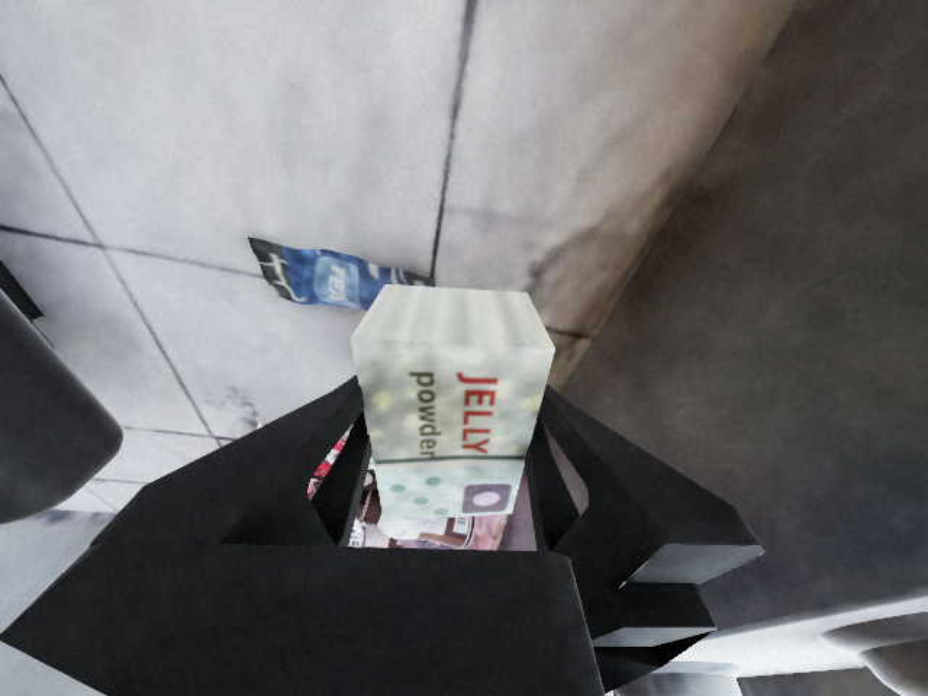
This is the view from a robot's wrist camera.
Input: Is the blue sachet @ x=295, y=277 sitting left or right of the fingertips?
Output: left
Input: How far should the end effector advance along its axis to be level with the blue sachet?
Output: about 8.1 centimetres
